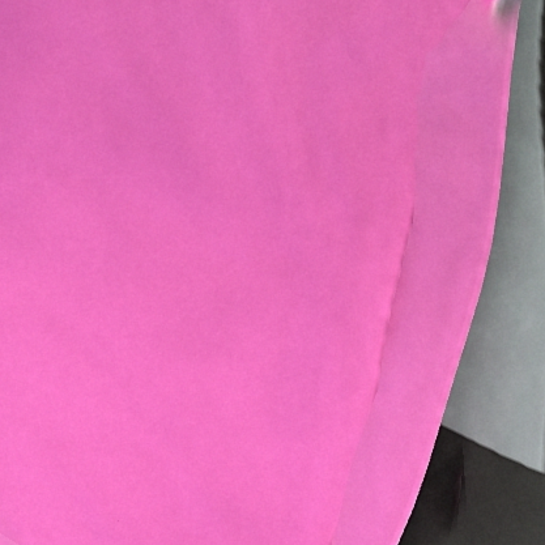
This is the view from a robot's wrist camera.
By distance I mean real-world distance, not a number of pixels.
Prompt: How far do you reckon the spot at (326, 451) is from the spot at (188, 277)? A rough figure will do. Don't use digits.
Response: Three centimetres

Prompt: What's the depth to the spot at (124, 25)? A rough figure will do. Don't use digits.
Response: Thirteen centimetres

Prompt: Estimate, in the real 3D scene, the distance from the spot at (528, 529) to the spot at (115, 62). A rough figure will do. Don't use digits.
Response: Ten centimetres

Prompt: The spot at (326, 451) is less than 35 centimetres from camera, true?
Response: Yes

Prompt: What's nearer the camera in this picture, the spot at (115, 62) or the spot at (245, 420)?
Response: The spot at (115, 62)

